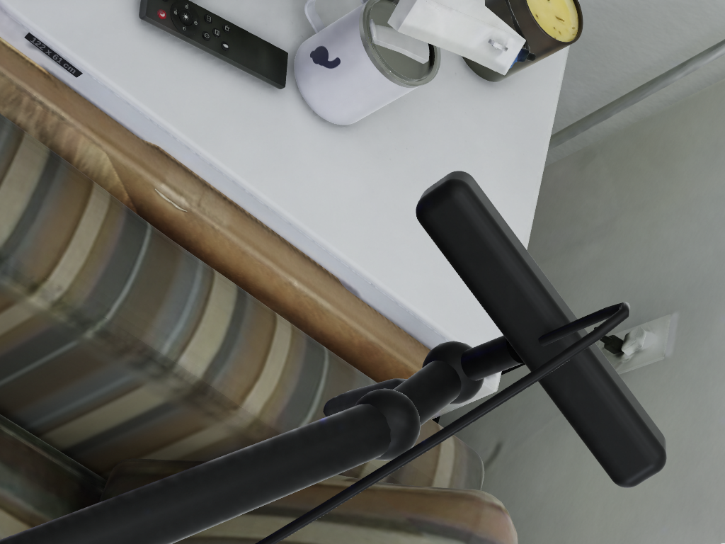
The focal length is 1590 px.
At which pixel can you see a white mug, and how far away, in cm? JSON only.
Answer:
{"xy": [333, 58], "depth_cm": 140.5}

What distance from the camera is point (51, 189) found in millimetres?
1289

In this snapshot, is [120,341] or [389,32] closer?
[120,341]

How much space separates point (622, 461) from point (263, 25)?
30.82 inches

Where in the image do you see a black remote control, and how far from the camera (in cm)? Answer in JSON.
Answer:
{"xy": [205, 33], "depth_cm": 136.7}

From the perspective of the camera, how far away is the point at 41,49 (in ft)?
4.213

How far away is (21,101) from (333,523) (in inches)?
17.12

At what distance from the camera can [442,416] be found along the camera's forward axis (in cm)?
227.9

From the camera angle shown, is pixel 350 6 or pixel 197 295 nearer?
pixel 197 295

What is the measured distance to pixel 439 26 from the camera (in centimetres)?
134.8

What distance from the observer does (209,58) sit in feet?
4.538

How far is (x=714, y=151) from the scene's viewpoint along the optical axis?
214.4 centimetres

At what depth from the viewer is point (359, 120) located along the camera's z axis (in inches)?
57.75

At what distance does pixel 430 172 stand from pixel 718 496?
53.2cm

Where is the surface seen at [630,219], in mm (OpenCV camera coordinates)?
(372, -72, 2201)

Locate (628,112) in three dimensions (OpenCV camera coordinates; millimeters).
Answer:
(389, -233, 2322)

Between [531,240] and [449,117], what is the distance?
0.813 metres

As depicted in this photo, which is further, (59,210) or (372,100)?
(372,100)

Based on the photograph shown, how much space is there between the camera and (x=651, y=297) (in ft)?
6.775
